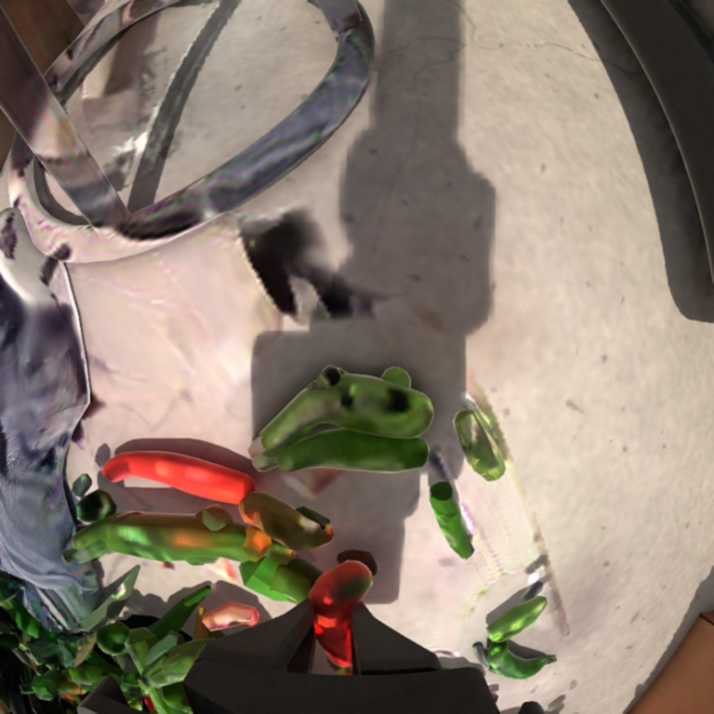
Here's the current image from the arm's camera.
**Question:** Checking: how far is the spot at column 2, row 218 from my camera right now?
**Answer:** Around 0.136m

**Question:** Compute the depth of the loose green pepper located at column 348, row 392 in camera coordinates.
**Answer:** Around 0.145m

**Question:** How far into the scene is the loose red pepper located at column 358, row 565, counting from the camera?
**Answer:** Around 0.122m

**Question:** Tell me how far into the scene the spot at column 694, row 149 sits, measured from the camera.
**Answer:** Around 0.119m

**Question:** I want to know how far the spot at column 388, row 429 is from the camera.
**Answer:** Around 0.146m

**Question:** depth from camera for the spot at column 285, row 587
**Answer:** Around 0.140m

